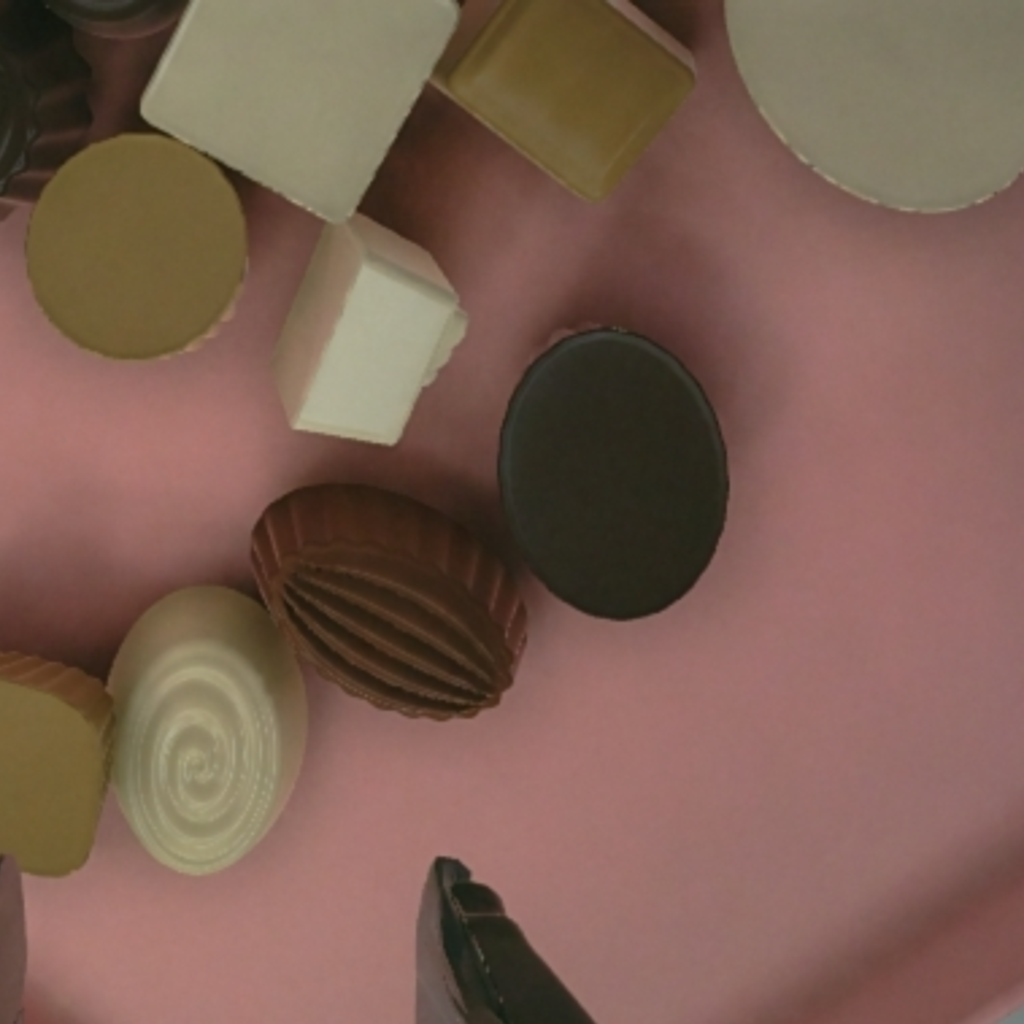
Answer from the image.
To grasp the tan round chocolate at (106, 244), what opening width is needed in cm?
2.6

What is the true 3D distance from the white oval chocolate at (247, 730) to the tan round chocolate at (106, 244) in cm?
6.5

